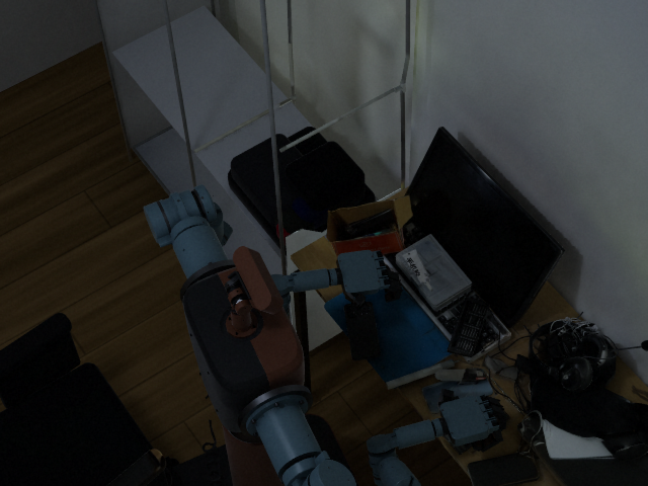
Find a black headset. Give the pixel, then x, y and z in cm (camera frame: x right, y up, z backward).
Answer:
(578, 373), at (61.0, -31.2, -321.3)

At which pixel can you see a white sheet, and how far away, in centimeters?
[571,443], 318.3 centimeters

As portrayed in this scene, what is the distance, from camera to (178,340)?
14.060 ft

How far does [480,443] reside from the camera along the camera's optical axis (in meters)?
3.141

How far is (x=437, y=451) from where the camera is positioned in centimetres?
405.3

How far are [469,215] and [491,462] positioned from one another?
636 mm

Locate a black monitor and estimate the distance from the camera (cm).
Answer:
[469, 196], 341.5 cm

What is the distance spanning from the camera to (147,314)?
14.248ft

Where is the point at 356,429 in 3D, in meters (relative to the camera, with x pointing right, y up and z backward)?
(0.100, -0.570, -4.098)

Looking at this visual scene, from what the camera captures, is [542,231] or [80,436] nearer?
[542,231]

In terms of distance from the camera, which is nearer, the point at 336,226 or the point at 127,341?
the point at 336,226

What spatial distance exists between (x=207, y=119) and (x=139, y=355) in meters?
0.787

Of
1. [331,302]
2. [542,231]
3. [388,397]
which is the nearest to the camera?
[542,231]

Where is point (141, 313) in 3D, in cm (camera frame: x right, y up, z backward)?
(-59.2, -22.8, -434.5)

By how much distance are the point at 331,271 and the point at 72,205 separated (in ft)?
5.266

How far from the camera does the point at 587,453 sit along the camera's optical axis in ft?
10.408

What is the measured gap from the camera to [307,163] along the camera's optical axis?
3.730 meters

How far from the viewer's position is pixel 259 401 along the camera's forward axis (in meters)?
2.749

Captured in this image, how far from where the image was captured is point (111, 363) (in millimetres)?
4243

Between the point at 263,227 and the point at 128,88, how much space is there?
0.908 metres
